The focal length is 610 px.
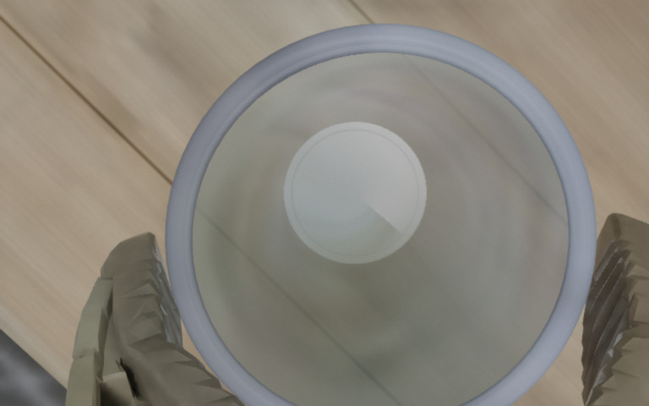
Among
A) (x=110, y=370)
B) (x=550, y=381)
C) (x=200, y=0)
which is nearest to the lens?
(x=110, y=370)

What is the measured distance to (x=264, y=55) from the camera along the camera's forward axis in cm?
36.7

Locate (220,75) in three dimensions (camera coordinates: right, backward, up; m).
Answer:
(-0.064, -0.369, 0.077)

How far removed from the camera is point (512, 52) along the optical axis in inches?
14.44

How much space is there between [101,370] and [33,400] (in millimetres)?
673

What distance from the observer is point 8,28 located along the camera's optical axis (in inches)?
14.39

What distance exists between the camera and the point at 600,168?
1.230ft

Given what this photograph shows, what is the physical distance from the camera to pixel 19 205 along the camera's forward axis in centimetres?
37.8

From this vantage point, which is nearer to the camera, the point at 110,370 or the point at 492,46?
the point at 110,370

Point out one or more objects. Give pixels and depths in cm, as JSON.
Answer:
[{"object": "translucent plastic cup", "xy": [409, 192], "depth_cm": 26.6}]

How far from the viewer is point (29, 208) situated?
1.241 feet

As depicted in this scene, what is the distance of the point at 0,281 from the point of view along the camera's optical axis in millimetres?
384

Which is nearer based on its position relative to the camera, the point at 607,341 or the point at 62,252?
the point at 607,341

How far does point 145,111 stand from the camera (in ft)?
1.22

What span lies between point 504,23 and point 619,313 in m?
0.28

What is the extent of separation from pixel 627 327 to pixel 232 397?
75mm

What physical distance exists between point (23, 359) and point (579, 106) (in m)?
0.65

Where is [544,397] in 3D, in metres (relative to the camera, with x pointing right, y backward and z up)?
(0.143, -0.392, -0.126)
